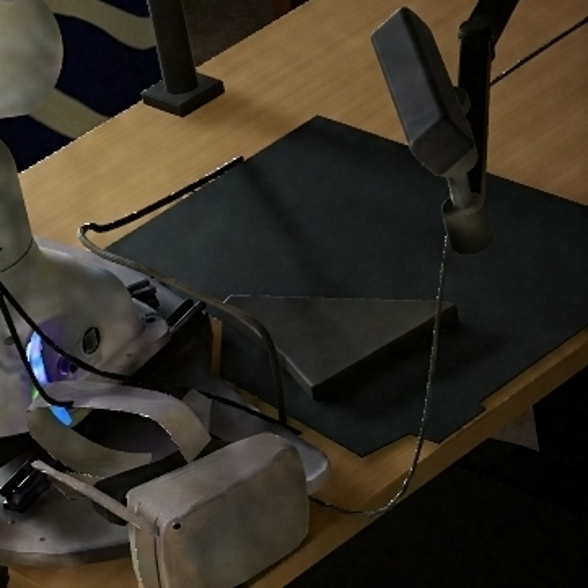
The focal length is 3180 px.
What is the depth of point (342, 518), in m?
2.50
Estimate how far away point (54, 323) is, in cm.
261.1
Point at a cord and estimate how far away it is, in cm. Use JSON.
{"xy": [129, 219], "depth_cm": 280.4}
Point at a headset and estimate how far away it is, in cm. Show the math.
Location: (196, 499)
Opposite edges: (54, 484), (306, 484)
Apparent size = 306 - 54 = 252 px
True size ≈ 20.2 cm
Depth = focal length · true size / apparent size = 3180 · 20.2 / 252 = 254.9 cm
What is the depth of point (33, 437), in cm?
255.5
